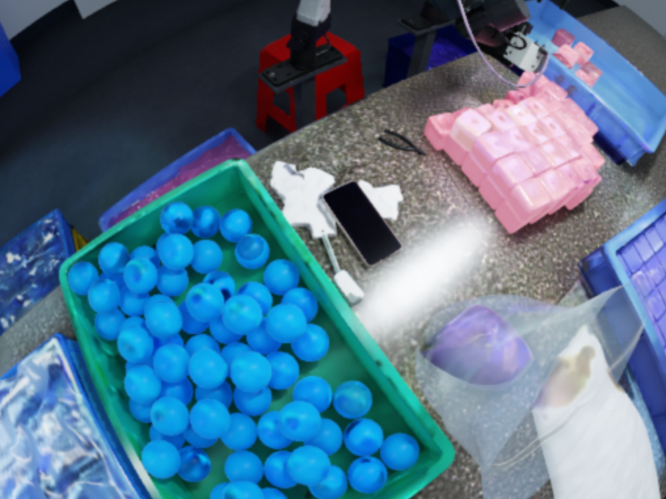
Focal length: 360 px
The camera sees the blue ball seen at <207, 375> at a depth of 44 cm.
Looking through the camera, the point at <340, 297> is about 50 cm away.
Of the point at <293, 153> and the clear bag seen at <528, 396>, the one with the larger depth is the point at <293, 153>.
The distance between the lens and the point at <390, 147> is 71 cm.
